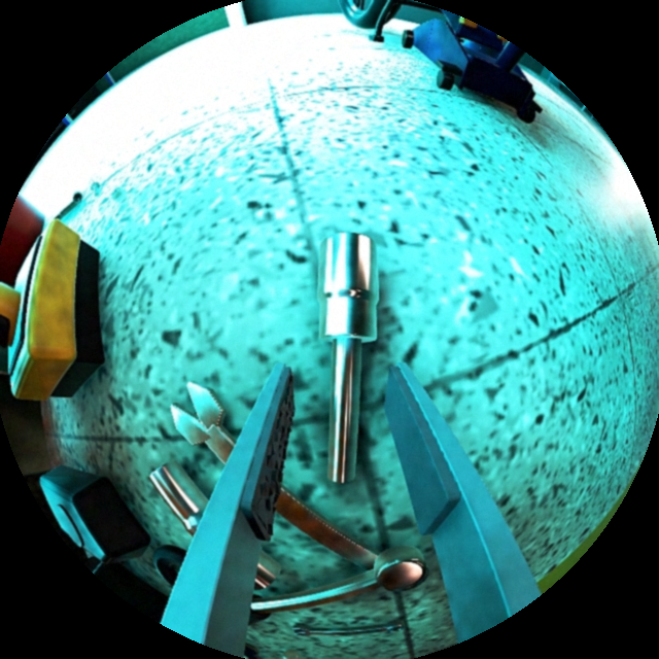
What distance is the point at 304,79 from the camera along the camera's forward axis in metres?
0.173

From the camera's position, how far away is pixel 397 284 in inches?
4.41

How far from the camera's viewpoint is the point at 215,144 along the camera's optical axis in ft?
0.479

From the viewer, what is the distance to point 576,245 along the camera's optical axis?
0.115 meters

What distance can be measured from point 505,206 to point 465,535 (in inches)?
7.56

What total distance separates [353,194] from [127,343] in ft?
0.567

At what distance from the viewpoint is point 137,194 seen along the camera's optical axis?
5.58 inches

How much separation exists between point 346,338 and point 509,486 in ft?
0.438

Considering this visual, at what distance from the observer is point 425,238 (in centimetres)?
11.7

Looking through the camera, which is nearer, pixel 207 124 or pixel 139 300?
pixel 139 300

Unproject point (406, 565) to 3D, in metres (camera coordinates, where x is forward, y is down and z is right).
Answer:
(0.065, 0.110, 0.036)

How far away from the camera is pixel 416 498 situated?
44 mm

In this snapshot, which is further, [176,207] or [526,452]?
[176,207]

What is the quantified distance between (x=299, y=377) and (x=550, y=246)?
0.667 ft

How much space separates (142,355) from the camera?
0.110m

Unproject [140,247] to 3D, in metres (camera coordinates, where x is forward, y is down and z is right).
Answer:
(0.127, -0.061, -0.140)

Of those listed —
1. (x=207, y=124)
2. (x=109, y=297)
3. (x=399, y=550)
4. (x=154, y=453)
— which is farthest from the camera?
(x=207, y=124)
